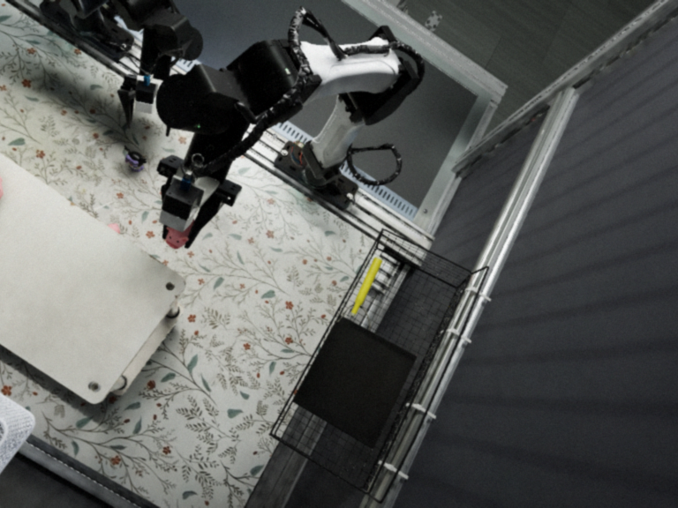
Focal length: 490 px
1. Can you measure the yellow cylinder at pixel column 370, row 279 to point column 411, row 176? In cm, please. Format: JSON
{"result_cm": 49.2}
2. Can you measure the black flat box at pixel column 351, row 404 to point column 448, row 130? In cm, please. Format: JSON
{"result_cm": 82.5}
3. Can you measure point column 56, row 295 to point column 229, row 336? In cm, please. Format: JSON
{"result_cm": 43.3}
4. Can you measure point column 538, row 444 to point column 52, row 241? In cm, please. Format: JSON
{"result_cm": 61.7}
5. Distance from camera: which is greater, point column 411, row 176 or the black flat box at pixel column 351, row 404? Format: JSON
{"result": "point column 411, row 176"}
6. camera to the yellow cylinder at pixel column 370, row 279 distance pls
In cm, please. Format: JSON
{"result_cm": 82.1}
7. Please report the distance between the lens and point column 448, row 130. In cm, please. Format: JSON
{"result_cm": 130.5}
